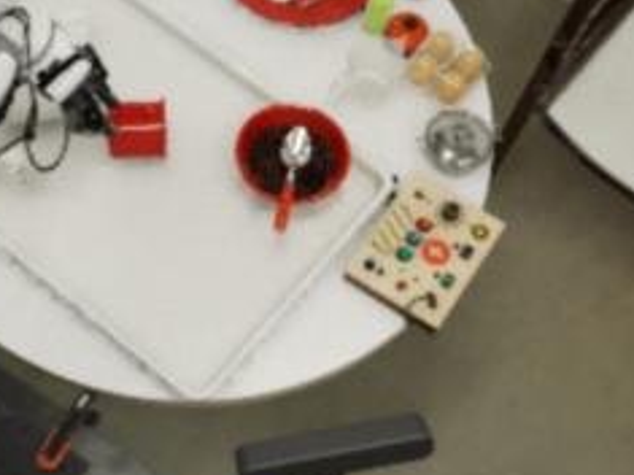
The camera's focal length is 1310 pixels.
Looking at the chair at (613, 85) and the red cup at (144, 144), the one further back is the chair.
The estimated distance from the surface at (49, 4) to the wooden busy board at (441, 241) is 69 centimeters.
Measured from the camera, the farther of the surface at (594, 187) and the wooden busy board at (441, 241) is the surface at (594, 187).
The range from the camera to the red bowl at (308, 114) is 189 centimeters.
